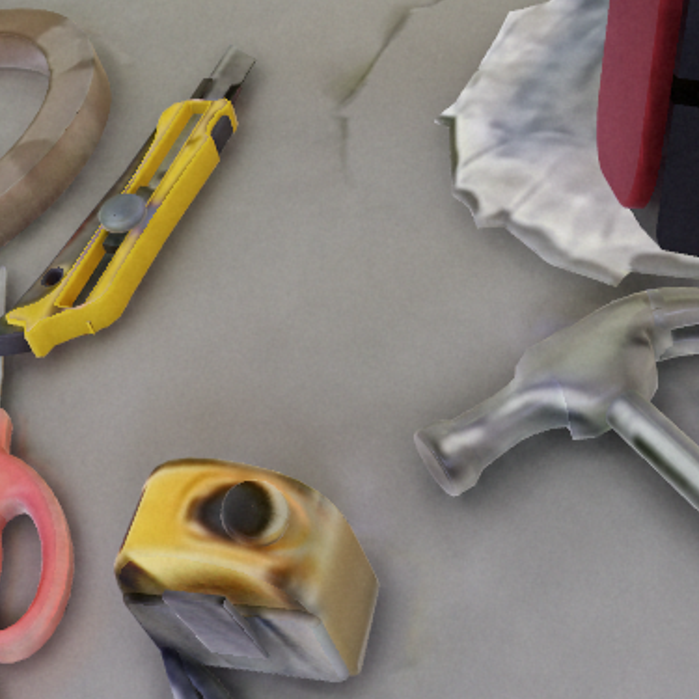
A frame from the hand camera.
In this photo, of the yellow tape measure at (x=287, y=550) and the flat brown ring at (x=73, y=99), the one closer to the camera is the yellow tape measure.
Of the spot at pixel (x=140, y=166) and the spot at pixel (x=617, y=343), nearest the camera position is the spot at pixel (x=617, y=343).
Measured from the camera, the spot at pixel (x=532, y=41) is 46.9 cm away.
